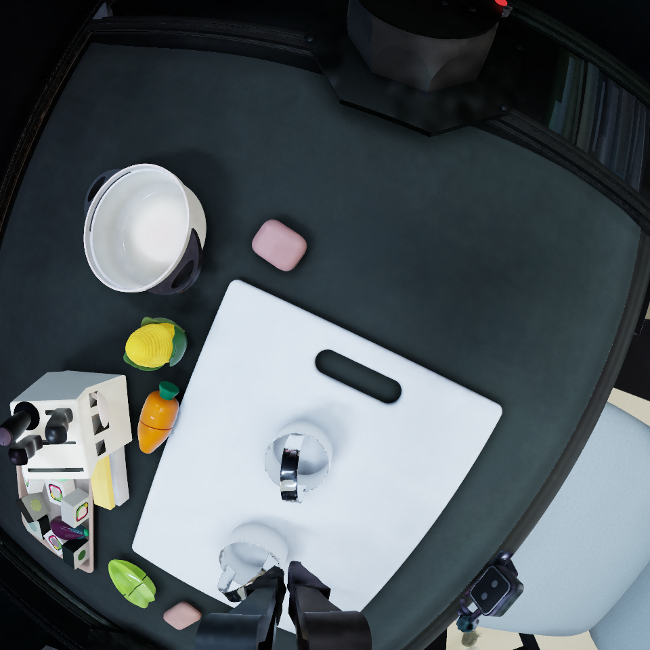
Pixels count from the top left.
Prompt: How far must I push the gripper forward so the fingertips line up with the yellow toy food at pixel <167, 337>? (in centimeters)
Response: Close to 12 centimeters.

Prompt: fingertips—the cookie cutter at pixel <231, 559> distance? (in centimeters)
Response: About 22 centimeters from the cookie cutter at pixel <231, 559>.

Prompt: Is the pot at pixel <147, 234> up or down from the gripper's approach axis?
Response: To aim directly at the pot at pixel <147, 234>, the end effector must shift, in its own frame, up.

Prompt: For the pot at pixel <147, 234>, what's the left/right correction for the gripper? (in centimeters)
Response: Best guess: 14 centimeters to the left.

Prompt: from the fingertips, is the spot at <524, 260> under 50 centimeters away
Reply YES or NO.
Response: YES

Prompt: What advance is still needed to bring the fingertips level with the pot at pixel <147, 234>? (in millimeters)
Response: About 156 millimeters along the axis.

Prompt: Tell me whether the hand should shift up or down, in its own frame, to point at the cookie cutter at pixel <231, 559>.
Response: In the gripper's frame, the vertical direction toward the cookie cutter at pixel <231, 559> is down.

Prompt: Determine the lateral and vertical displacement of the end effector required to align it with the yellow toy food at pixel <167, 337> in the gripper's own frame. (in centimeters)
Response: The alignment correction needed for the yellow toy food at pixel <167, 337> in the gripper's own frame is 10 centimeters to the left and 13 centimeters up.

